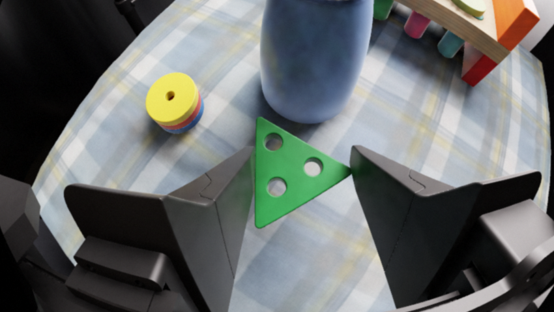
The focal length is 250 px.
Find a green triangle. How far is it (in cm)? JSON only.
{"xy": [283, 168], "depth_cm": 11.0}
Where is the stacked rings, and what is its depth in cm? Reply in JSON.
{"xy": [165, 89], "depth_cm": 17.2}
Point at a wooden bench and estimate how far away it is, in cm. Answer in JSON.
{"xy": [479, 37], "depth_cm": 16.7}
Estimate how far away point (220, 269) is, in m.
0.060
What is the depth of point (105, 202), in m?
0.036
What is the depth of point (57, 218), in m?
0.143
